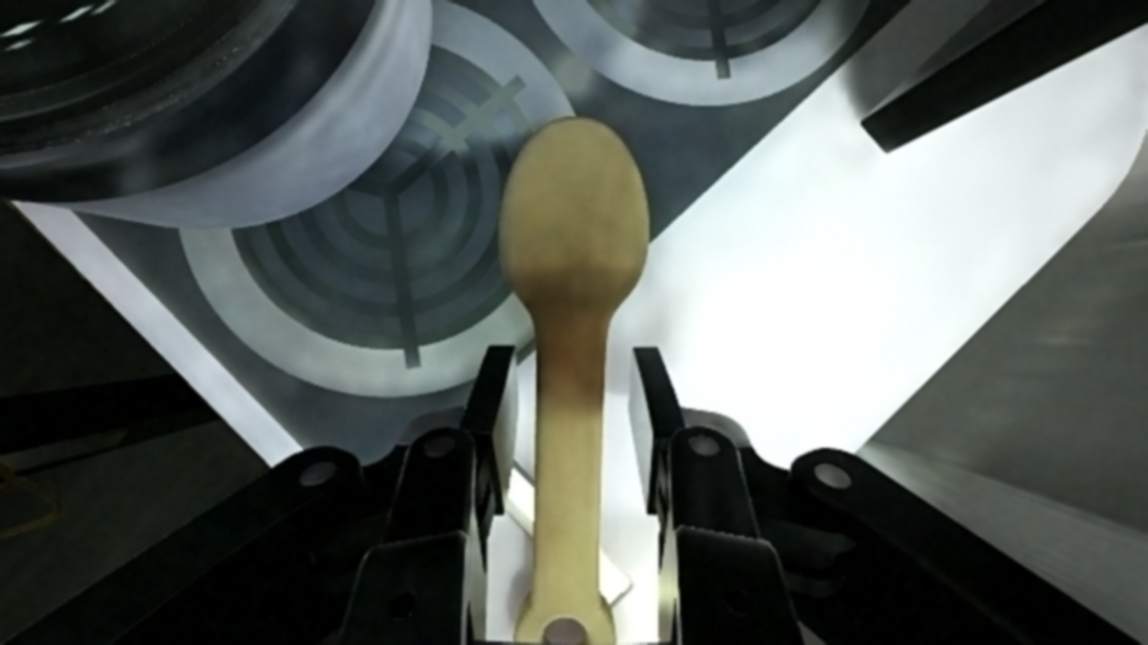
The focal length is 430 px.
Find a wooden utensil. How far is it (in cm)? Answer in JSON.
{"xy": [601, 239], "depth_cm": 11.7}
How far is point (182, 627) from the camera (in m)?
0.050
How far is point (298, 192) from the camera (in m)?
0.103
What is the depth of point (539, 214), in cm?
11.8
